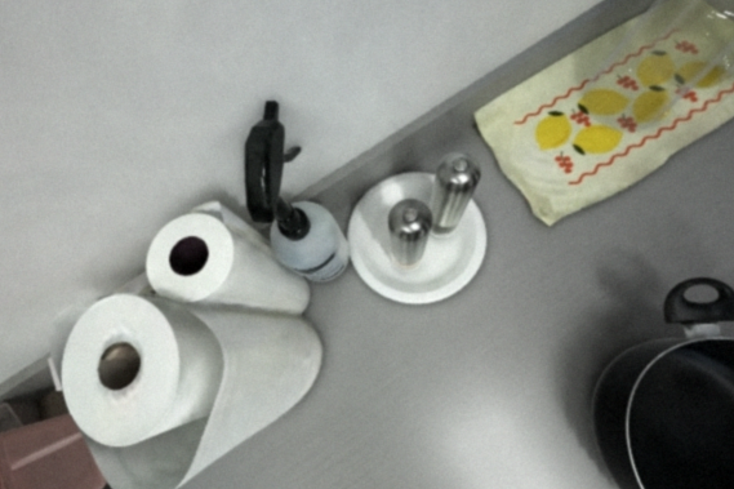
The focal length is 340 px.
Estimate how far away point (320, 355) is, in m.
0.54
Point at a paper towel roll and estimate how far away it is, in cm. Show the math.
Position in the image: (130, 365)
Edges: (150, 294), (233, 447)
Apparent size = sqrt((233 - 150)^2 + (447 - 294)^2) = 174 px
Actual size ≈ 16.8 cm
Depth = focal length * actual size / apparent size = 340 * 16.8 / 174 = 32.8 cm
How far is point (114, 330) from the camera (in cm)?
31.1
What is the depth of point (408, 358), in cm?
53.2
